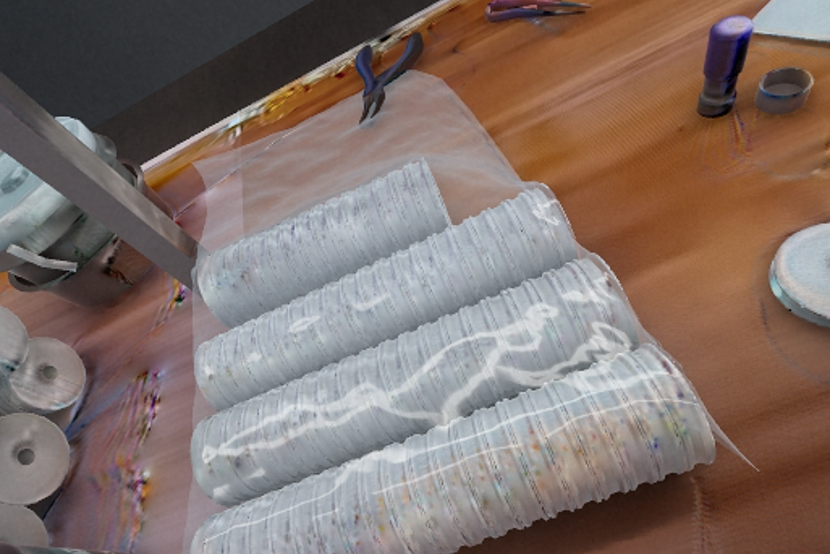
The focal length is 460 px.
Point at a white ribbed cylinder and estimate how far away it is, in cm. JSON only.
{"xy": [557, 485], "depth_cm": 18.5}
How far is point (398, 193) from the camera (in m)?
0.284
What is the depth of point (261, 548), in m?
0.210
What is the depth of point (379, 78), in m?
0.446
